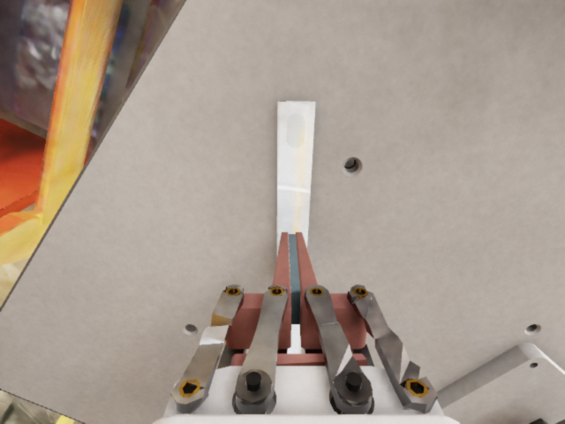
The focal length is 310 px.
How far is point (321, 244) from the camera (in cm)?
22.1
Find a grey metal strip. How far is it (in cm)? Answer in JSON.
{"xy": [303, 122], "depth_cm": 18.0}
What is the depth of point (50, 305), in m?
0.246
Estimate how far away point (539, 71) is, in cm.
17.1
